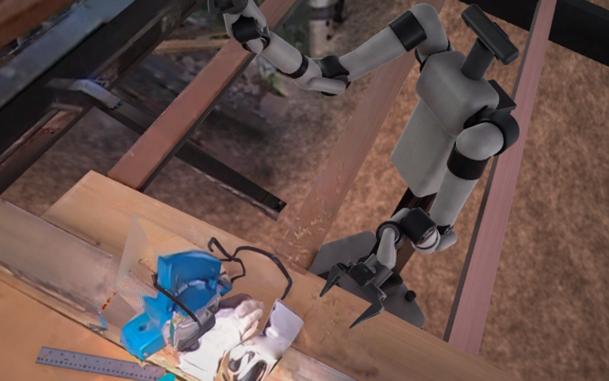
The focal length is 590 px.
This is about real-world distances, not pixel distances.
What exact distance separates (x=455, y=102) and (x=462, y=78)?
0.065 meters

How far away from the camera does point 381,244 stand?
1229 mm

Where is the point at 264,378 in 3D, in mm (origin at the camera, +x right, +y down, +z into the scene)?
(-85, 400, 1261)

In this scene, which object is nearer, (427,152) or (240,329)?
(240,329)

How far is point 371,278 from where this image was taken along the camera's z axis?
1159 millimetres

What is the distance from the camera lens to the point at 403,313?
2.327 meters

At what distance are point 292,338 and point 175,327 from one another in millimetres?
266

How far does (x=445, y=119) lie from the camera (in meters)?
1.480

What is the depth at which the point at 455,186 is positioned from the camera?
1.405m

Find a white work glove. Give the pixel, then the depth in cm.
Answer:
(200,367), 123.5 cm

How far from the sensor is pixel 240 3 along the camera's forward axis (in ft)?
3.620

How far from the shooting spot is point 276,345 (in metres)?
1.293

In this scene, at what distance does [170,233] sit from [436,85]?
29.25 inches

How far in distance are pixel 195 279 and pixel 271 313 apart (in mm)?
197

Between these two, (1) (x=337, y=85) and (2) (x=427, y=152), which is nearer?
(1) (x=337, y=85)

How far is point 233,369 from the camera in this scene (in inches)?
49.34

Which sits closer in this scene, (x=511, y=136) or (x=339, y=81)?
(x=511, y=136)

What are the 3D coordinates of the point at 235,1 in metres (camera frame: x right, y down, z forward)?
(-0.129, -0.352, 1.099)

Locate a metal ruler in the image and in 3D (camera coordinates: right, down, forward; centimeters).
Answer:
[131,371], at (-37.5, 39.0, 127.8)
